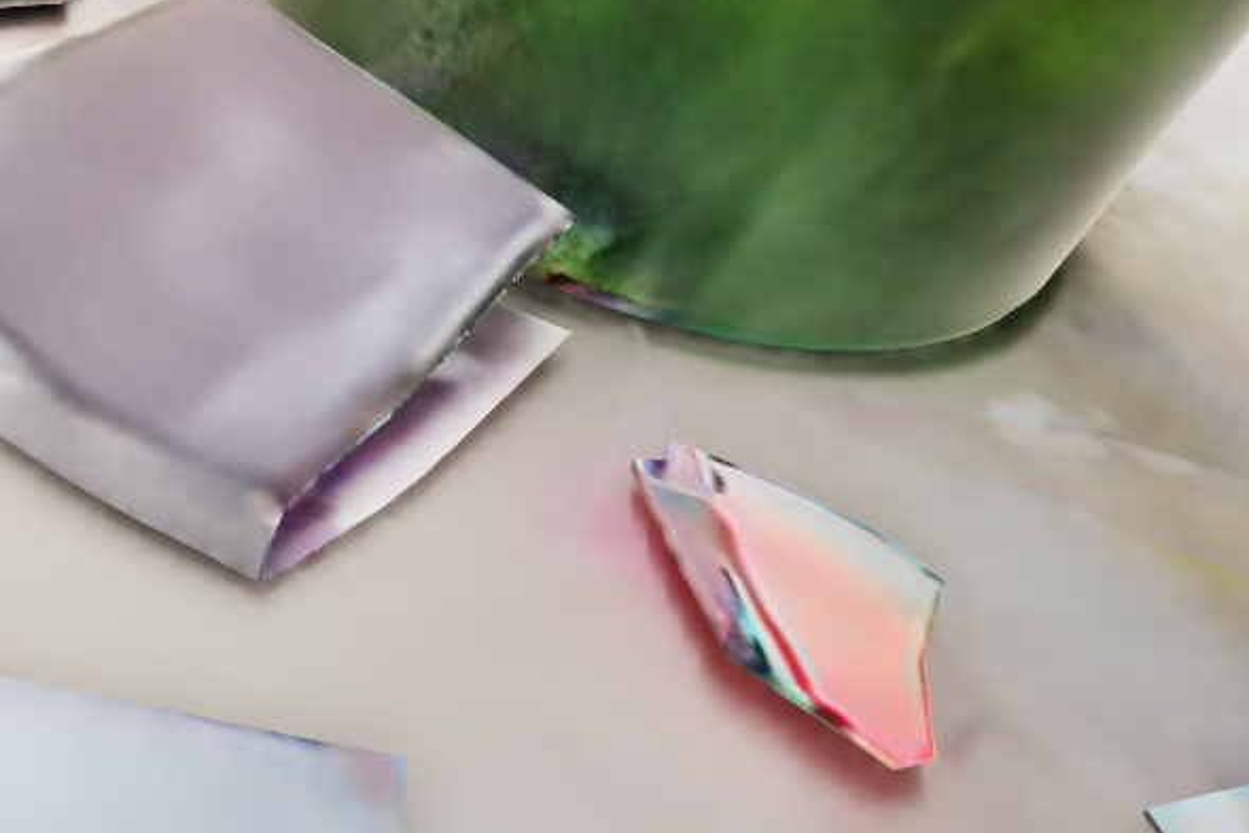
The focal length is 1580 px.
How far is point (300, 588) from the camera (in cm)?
12.5
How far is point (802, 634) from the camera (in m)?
0.13
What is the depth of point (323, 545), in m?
0.13
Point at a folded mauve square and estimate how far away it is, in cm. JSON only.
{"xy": [141, 187], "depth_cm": 13.5}
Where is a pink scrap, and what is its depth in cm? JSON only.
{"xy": [823, 588], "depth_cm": 13.6}
